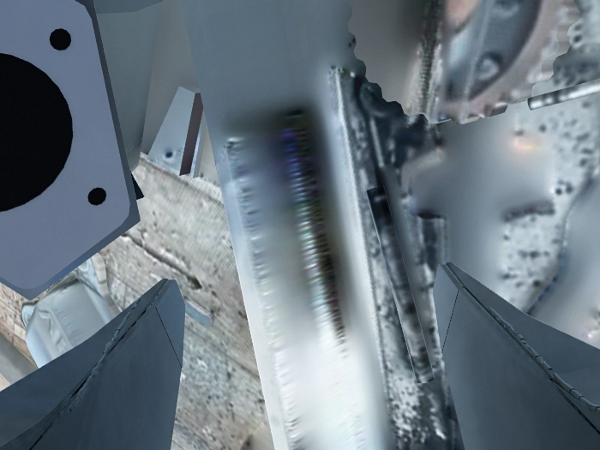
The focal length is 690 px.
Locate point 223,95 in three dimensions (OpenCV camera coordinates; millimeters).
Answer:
(-30, -51, 274)

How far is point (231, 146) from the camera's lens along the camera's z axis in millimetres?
277

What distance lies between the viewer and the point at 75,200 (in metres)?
0.25

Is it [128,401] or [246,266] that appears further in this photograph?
[246,266]

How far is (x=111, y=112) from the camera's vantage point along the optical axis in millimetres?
243

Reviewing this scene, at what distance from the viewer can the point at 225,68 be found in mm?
275

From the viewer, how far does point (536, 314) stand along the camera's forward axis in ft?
0.87

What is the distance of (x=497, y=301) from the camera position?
0.12 meters

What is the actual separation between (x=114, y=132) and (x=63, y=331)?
20.2 centimetres

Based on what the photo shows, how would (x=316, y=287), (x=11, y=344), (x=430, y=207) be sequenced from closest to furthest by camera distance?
1. (x=430, y=207)
2. (x=316, y=287)
3. (x=11, y=344)

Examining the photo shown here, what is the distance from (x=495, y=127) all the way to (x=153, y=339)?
17.5 centimetres

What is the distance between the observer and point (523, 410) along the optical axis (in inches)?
3.72

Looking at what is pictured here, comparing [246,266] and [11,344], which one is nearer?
[246,266]

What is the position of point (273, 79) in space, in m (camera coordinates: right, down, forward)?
(-0.011, -0.061, 0.291)

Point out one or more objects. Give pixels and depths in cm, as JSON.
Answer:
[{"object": "dark metal rod", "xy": [395, 267], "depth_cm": 28.7}, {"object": "thin silver rod", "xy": [535, 102], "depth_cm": 24.2}]

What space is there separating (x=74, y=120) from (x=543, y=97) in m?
0.16

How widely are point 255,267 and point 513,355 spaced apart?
193mm

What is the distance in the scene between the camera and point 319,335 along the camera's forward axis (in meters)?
0.30
